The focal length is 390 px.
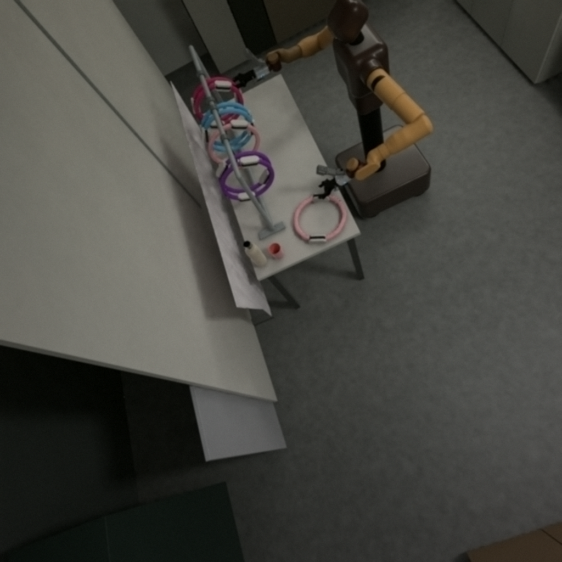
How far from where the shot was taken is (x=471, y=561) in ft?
6.054

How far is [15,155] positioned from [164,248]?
77.3 cm

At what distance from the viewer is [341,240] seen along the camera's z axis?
1979 millimetres

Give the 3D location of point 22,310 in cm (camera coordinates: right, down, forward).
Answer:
(-57.7, 6.7, 86.2)

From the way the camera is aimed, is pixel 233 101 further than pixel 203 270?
Yes

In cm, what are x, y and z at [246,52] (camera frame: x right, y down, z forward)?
(-18.1, -118.1, 200.4)

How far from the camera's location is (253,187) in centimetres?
207.1

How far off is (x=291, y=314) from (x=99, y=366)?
140.2 cm

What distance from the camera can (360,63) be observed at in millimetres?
1747

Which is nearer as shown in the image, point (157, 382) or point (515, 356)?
point (515, 356)

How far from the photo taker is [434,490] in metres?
2.105

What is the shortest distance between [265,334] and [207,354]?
3.229ft

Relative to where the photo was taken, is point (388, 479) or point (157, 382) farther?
point (157, 382)

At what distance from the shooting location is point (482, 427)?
214.0cm

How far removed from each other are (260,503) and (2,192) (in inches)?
84.84

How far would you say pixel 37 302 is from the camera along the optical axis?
0.914 metres

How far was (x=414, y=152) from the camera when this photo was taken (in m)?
2.557
